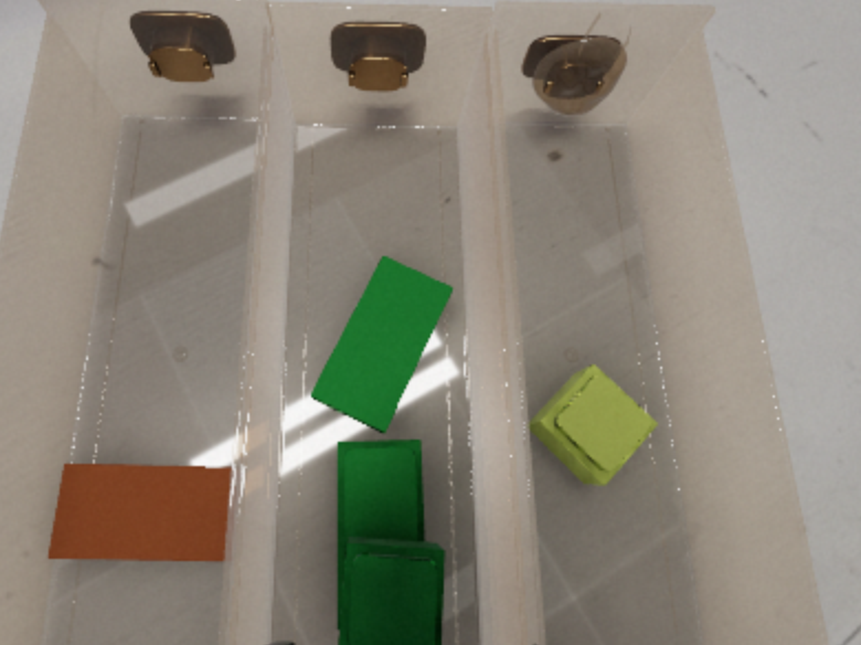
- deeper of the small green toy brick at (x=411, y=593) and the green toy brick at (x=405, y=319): The green toy brick
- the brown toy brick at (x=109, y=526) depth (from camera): 8 inches
